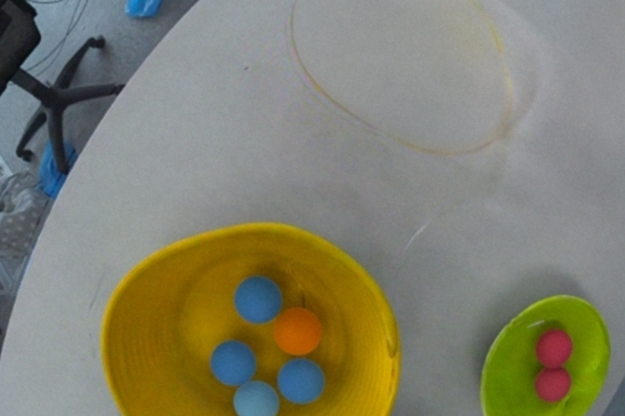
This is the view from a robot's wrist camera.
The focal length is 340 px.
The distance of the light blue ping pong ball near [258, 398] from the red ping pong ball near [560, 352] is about 273 mm.
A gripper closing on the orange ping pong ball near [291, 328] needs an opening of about 38 mm.
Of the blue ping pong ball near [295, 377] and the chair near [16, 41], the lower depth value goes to the blue ping pong ball.
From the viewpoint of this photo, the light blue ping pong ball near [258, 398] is 247 mm away.
